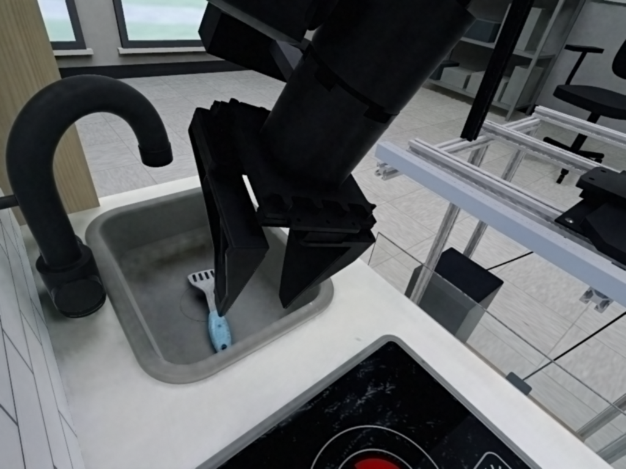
How far back from the lens is point [304, 284]?
~24.6 cm

What is the distance between the camera and the spatula at [224, 340]?
~35.3 cm

Of point [218, 149] and point [236, 358], which sits deeper in the scene?
point [236, 358]

What depth does the camera see point [596, 245] at?
~32.8 cm

What's the distance from my viewpoint to point [30, 294]?
~26.5 cm

